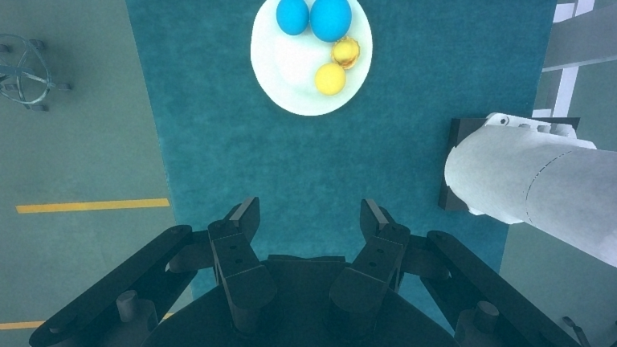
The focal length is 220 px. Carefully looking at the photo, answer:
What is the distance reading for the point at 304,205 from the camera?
0.446m

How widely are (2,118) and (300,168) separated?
167.3 cm

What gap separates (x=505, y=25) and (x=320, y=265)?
504 millimetres

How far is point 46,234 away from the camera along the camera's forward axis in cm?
127.3

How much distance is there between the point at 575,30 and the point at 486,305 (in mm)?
703

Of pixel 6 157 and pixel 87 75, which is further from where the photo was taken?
pixel 6 157

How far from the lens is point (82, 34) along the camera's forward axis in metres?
0.997

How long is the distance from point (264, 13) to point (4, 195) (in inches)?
73.11

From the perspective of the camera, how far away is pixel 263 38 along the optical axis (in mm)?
354

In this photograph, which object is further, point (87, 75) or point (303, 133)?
point (87, 75)

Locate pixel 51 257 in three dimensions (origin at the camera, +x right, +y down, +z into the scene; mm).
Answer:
(-1533, 501, 1316)

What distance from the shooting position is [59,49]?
3.325ft

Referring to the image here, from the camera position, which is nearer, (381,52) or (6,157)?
(381,52)

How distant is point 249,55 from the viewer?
1.218ft

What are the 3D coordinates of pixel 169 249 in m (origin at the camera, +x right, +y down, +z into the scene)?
(-0.056, 0.031, 0.090)

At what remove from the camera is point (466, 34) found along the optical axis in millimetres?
363

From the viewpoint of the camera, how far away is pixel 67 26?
0.989 metres

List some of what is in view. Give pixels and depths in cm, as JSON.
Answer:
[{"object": "yellow ball", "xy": [328, 79], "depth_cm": 33.3}, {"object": "small blue ball", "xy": [294, 21], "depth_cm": 31.5}, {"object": "large blue ball", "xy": [326, 26], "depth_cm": 31.0}, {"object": "stool", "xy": [11, 68], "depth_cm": 91.1}]
